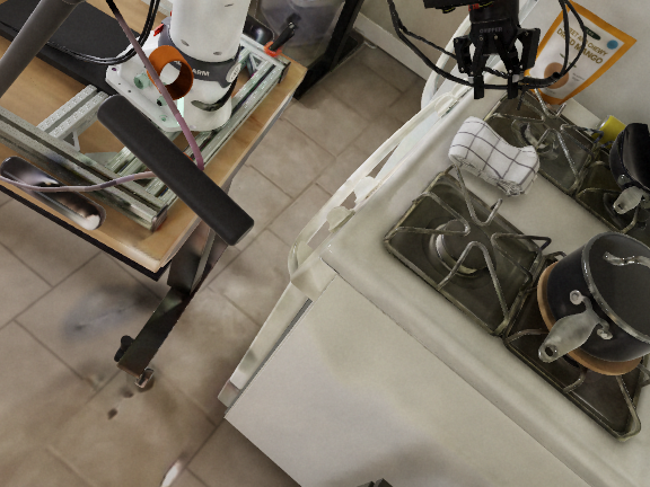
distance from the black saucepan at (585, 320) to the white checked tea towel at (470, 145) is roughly thirty-nine centimetres
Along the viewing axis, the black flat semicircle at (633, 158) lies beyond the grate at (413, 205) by nineteen centimetres.
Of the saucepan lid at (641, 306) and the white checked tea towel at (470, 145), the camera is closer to the saucepan lid.
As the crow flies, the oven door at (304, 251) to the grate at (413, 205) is nineteen centimetres.
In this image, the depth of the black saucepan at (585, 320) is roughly sixty centimetres.
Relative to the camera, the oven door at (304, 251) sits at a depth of eighty-five centimetres.
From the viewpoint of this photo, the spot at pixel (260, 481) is one hundred thirty-eight centimetres away.
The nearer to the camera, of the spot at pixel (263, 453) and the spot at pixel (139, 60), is the spot at pixel (139, 60).
